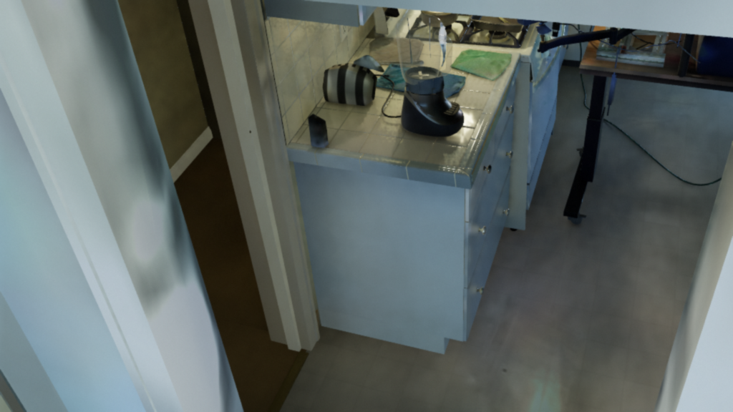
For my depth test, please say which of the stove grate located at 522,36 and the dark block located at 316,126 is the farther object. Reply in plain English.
The stove grate is further.
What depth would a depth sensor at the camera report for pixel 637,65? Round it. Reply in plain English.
Its depth is about 9 ft.
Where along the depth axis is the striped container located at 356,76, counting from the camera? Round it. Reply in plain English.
Its depth is about 8 ft.
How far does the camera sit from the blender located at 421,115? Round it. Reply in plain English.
About 8 ft.
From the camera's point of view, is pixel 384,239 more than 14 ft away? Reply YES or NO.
NO
